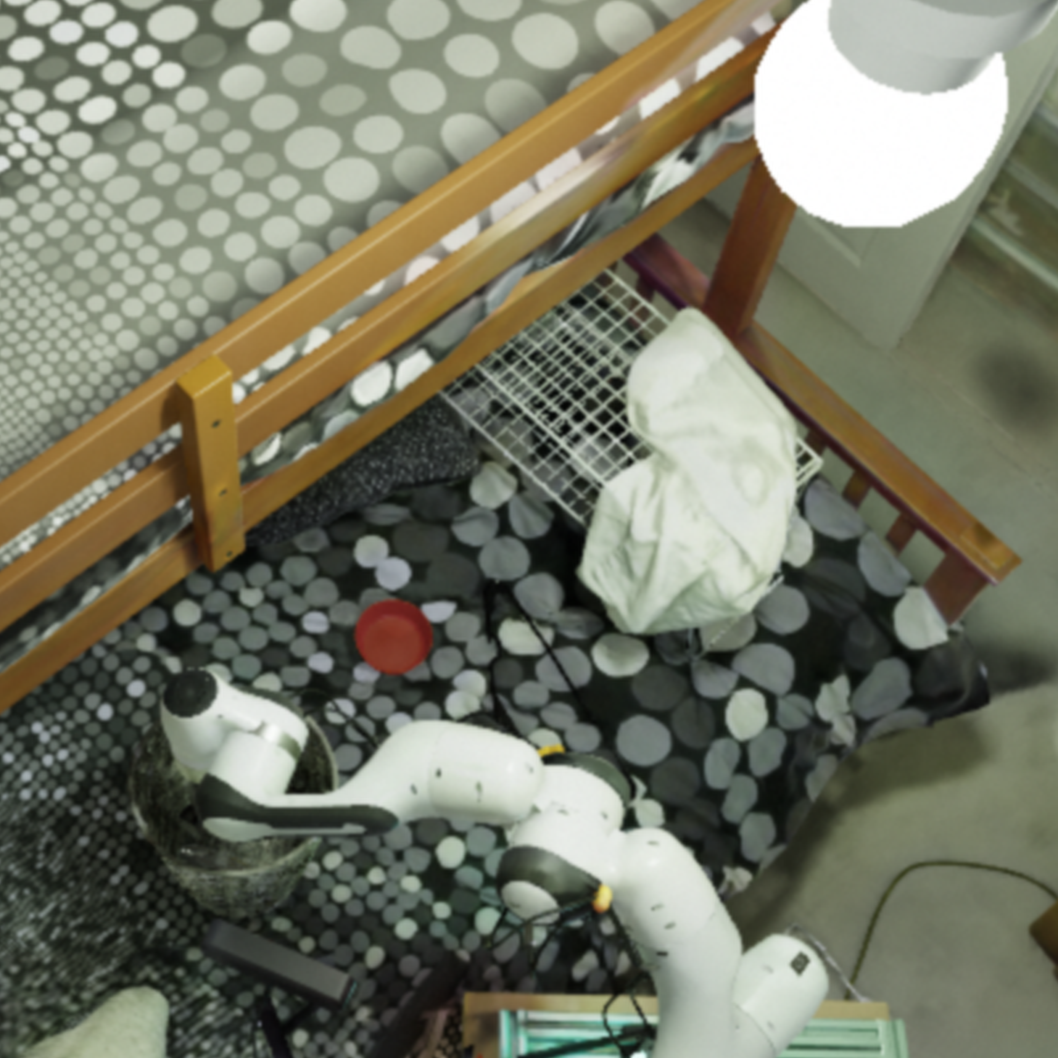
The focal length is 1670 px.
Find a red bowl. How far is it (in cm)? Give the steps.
Position in the image: (404, 639)
Endpoints: (394, 598), (394, 675)
Apparent size = 675 - 598 = 77 px
Actual size ≈ 12.0 cm
Distance = focal length · actual size / apparent size = 1670 · 12.0 / 77 = 260.3 cm
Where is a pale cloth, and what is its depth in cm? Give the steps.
Position in the image: (732, 489)
Endpoints: (660, 632), (736, 351)
Apparent size = √((736 - 660)² + (632 - 351)²) = 291 px
Actual size ≈ 42.2 cm
Distance = focal length · actual size / apparent size = 1670 · 42.2 / 291 = 242.2 cm
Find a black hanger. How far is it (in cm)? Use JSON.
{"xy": [497, 703], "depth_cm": 256.5}
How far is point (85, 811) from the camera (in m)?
2.487
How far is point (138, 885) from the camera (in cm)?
244.3
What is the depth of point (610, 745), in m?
2.547
